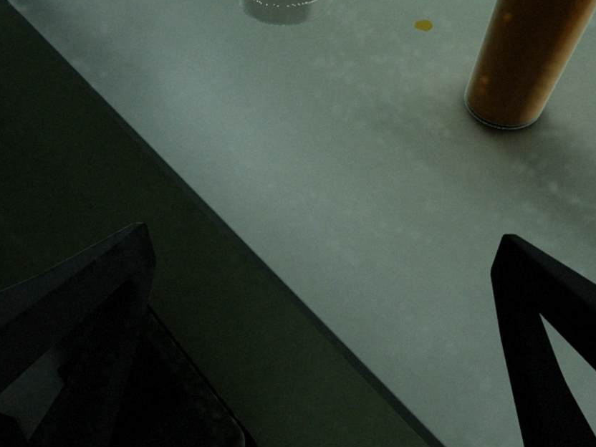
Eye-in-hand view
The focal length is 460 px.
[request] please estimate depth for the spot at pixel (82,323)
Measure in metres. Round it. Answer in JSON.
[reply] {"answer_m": 0.92}
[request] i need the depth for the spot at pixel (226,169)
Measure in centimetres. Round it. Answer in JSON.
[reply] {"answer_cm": 38}
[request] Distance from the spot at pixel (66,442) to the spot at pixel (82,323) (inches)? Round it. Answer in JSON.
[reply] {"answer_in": 36}
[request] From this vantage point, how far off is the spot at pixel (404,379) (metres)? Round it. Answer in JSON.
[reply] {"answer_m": 0.28}
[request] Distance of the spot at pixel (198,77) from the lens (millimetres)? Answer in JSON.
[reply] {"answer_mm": 440}
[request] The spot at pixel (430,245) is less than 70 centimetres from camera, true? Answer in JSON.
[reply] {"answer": true}
